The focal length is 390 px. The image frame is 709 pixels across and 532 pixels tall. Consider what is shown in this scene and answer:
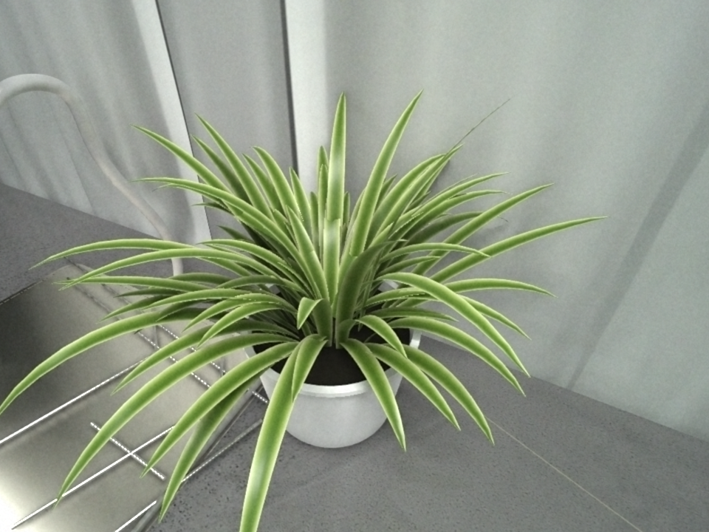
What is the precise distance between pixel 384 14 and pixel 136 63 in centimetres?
47.3

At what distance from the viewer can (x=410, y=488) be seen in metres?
0.453

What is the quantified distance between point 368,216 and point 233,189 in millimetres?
164

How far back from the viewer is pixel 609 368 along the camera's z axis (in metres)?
0.604

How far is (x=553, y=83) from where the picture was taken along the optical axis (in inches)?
16.35

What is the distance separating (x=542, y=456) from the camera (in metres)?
0.493

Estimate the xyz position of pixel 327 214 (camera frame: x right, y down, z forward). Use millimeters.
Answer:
(-35, -62, 467)

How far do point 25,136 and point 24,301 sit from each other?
55.2 centimetres

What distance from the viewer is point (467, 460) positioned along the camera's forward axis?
483mm

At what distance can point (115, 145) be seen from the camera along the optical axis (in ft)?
2.645

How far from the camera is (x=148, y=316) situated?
12.15 inches

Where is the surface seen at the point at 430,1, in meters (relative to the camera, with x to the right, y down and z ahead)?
(0.078, -0.283, 0.423)

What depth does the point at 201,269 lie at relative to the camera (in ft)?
2.535

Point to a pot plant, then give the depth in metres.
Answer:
[334, 262], 0.462 metres

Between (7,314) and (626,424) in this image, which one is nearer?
(626,424)

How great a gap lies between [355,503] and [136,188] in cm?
79.7

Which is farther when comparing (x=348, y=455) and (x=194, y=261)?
(x=194, y=261)

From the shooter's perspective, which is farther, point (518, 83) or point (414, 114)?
point (414, 114)
